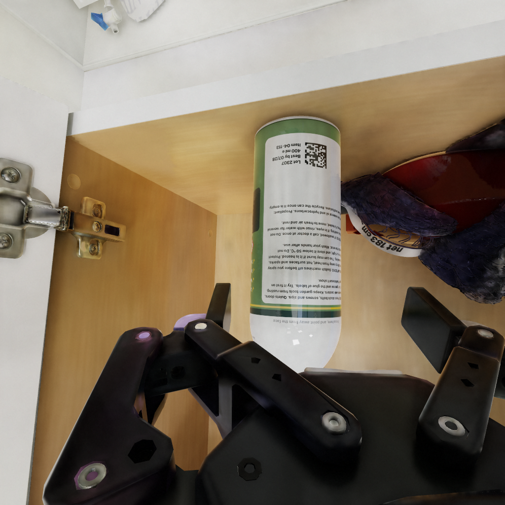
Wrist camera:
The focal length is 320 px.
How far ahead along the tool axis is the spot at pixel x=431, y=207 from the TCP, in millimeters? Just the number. 104
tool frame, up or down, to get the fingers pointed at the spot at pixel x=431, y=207 up
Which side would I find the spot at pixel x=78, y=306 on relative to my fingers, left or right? left
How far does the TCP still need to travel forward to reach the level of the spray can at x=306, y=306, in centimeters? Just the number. 2.2
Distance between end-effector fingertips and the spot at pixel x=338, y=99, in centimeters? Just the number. 12.0
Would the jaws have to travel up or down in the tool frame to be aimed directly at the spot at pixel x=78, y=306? down
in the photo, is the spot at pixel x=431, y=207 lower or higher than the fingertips higher
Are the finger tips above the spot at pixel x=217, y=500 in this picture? yes
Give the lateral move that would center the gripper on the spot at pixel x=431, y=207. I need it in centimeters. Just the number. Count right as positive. 11.1
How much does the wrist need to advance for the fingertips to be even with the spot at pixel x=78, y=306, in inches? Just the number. 3.1
